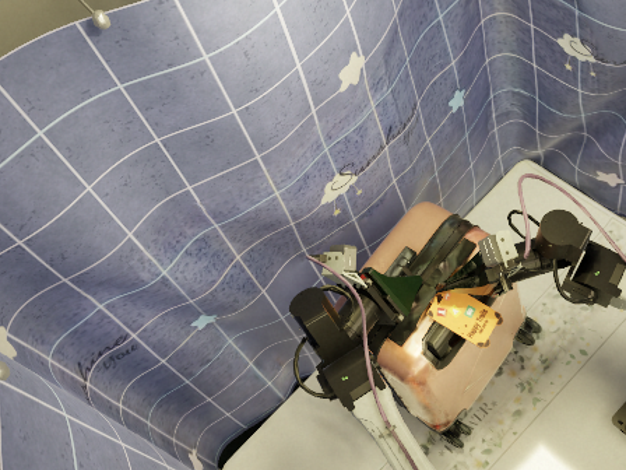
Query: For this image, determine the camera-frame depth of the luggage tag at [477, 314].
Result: Approx. 1.26 metres.
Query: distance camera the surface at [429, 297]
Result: Approx. 1.27 metres.
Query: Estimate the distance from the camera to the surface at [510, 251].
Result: Approx. 1.11 metres.
